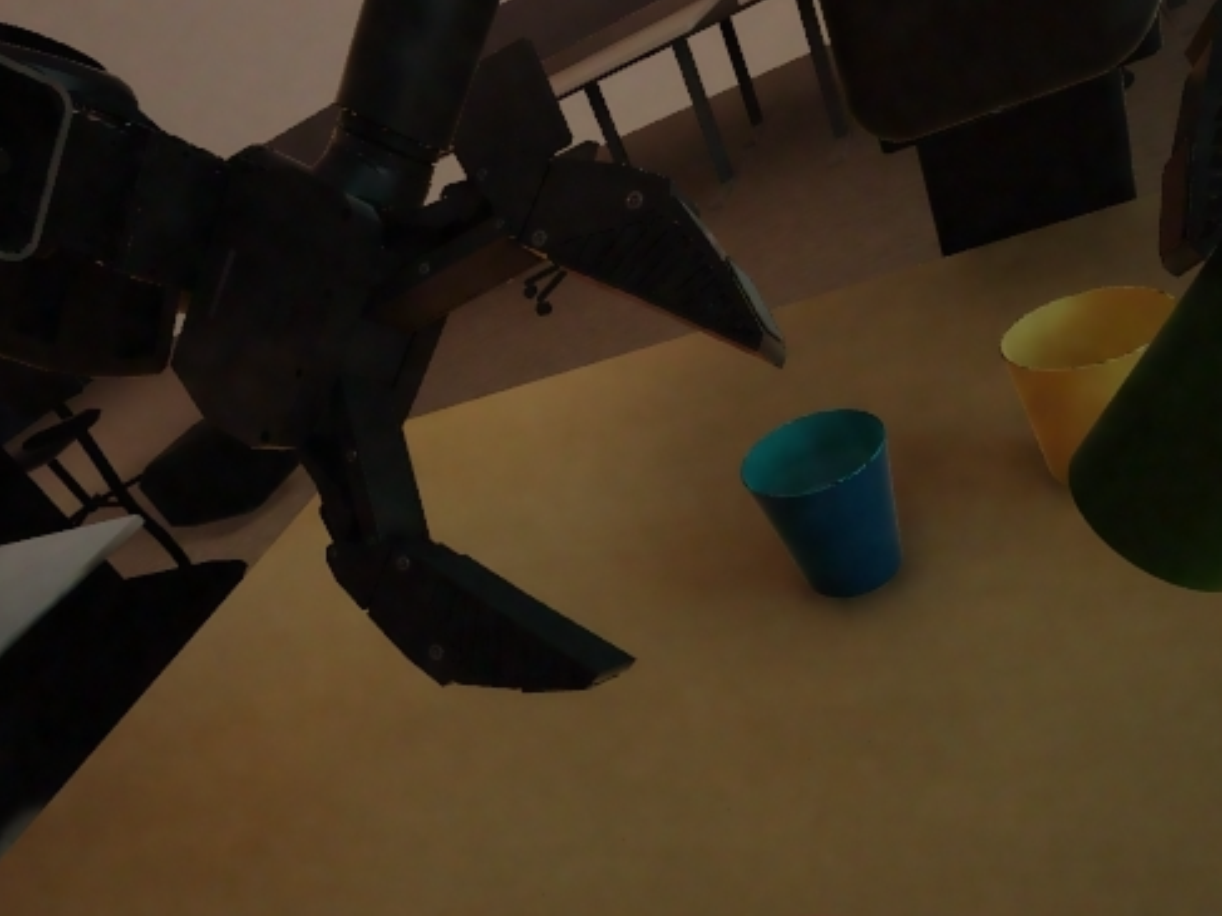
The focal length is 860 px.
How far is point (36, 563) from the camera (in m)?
1.219
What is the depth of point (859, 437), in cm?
47.2
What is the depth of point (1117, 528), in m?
0.224
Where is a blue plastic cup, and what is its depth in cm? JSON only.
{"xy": [831, 460], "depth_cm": 49.1}
